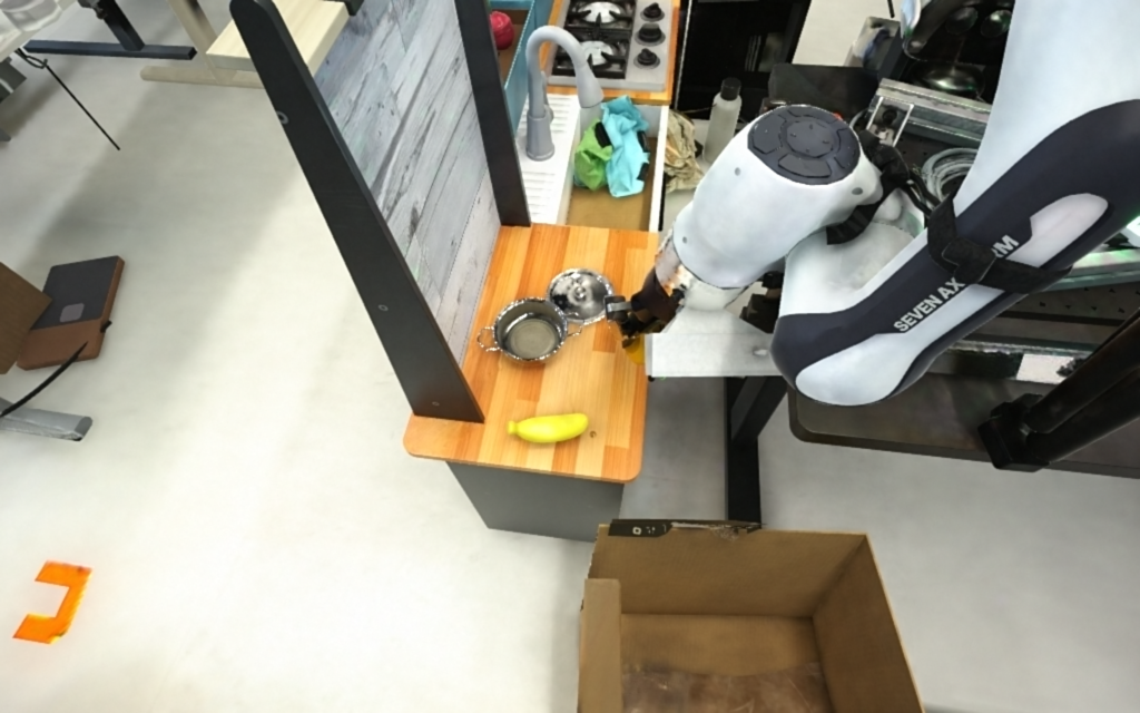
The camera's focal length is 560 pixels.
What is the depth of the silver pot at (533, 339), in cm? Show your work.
Actual size ~ 9.7 cm
Opposite edges: (517, 363), (543, 299)
Size in pixels = sqrt((543 - 517)**2 + (363 - 299)**2) = 69 px
Depth = focal length * actual size / size in pixels = 560 * 9.7 / 69 = 78.7 cm
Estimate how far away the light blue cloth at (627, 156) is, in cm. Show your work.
Actual size ~ 18.9 cm
Opposite edges: (623, 95), (630, 195)
Size in pixels = sqrt((630 - 623)**2 + (195 - 95)**2) = 100 px
Depth = focal length * actual size / size in pixels = 560 * 18.9 / 100 = 105.8 cm
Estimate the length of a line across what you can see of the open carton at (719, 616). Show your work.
Actual size ~ 44.0 cm
Opposite edges: (580, 616), (893, 616)
Size in pixels = 893 - 580 = 313 px
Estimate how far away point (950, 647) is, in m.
1.064
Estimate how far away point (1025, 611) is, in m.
1.091
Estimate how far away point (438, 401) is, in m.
0.667
